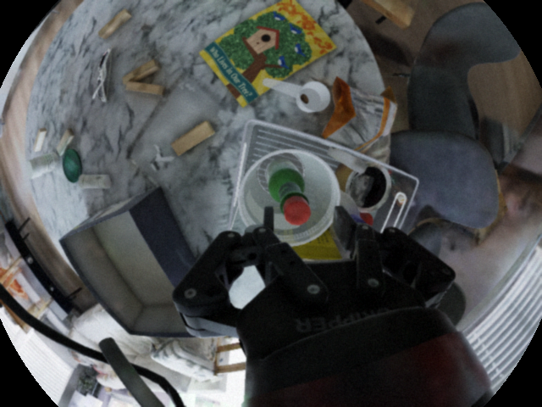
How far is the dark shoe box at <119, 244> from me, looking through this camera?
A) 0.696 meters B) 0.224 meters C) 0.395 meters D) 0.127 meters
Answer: C)
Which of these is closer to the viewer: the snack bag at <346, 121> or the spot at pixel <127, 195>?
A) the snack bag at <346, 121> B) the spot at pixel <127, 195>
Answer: A)
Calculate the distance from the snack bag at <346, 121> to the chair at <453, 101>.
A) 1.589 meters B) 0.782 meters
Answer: B)
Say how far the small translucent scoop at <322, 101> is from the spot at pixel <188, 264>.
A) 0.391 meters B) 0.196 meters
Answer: A)
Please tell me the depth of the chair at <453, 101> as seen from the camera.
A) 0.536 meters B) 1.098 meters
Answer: A)
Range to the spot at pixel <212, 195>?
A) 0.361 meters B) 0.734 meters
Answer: A)
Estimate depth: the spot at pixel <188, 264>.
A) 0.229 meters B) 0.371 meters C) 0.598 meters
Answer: B)
